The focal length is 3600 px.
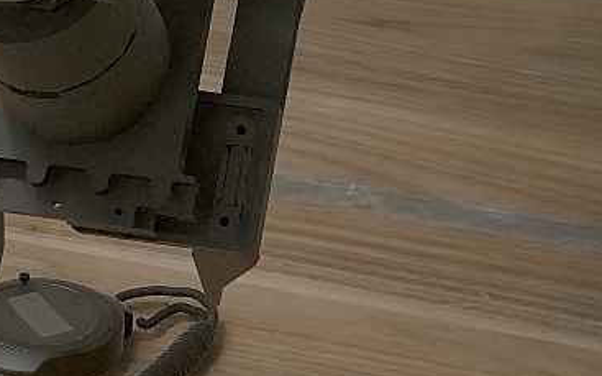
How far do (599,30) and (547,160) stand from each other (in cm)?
13.9

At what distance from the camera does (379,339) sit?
1429mm

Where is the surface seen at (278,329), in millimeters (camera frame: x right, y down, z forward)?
(-9, 56, 1433)

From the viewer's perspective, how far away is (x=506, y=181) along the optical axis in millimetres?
1553

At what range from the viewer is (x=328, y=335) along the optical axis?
1.430m

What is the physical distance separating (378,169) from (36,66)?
20.86 inches

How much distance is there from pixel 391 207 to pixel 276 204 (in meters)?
0.049

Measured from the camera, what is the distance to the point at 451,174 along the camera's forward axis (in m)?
1.557

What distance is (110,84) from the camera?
3.533 feet

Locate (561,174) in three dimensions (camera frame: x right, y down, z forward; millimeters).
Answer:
(113, -6, 1560)

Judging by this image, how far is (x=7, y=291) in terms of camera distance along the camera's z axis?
1.412m

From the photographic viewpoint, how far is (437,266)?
4.866 ft

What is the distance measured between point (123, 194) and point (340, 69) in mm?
536

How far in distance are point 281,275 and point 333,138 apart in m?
0.127

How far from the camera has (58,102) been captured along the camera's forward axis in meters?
1.075

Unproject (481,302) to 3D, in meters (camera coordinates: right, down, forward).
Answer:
(0.073, 0.046, 1.458)

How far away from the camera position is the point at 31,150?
1.119m
